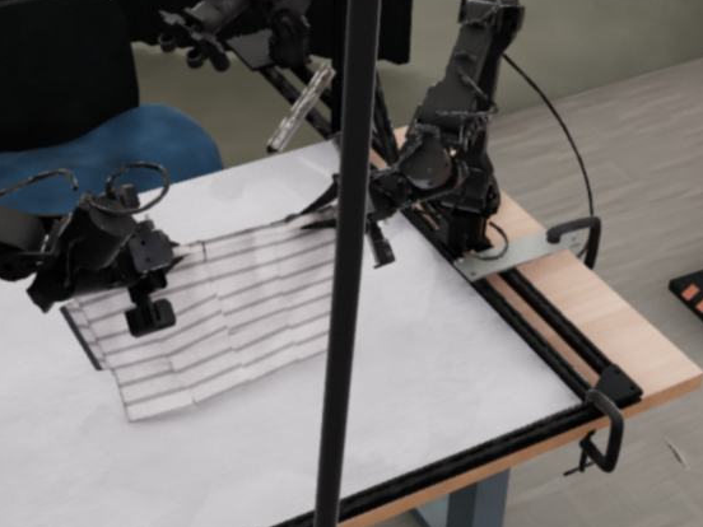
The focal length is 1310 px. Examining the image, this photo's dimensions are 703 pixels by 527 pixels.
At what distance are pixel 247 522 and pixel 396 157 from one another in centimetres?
72.3

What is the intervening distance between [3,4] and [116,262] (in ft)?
3.98

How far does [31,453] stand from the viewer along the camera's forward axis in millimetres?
1673

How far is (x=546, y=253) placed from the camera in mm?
1994

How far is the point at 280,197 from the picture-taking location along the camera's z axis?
2129 millimetres

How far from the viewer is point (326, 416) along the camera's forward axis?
373mm

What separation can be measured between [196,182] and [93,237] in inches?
29.37

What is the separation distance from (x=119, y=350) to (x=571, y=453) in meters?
1.33

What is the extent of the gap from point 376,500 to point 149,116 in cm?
131.2

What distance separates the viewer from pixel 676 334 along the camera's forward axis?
10.023ft

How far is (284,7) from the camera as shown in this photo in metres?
2.33

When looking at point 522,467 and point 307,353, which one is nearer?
point 307,353

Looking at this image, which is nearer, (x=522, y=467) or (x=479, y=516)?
(x=479, y=516)

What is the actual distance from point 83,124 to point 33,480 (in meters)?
1.19

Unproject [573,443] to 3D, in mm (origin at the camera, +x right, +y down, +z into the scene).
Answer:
(469, 380, 2770)

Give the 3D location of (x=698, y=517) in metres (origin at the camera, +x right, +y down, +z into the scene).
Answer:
(0.691, 0.506, 2.617)

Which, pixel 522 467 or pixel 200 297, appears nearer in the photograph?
pixel 200 297

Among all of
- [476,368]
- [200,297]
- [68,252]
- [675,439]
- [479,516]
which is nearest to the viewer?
[68,252]

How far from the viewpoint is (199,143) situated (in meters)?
2.63

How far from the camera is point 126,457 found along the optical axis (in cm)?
167.1

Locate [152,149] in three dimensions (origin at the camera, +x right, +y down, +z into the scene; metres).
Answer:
(-0.399, -0.228, 2.615)

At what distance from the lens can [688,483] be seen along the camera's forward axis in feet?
8.82

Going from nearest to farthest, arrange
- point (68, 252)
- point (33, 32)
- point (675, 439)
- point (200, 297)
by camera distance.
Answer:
point (68, 252) < point (200, 297) < point (33, 32) < point (675, 439)
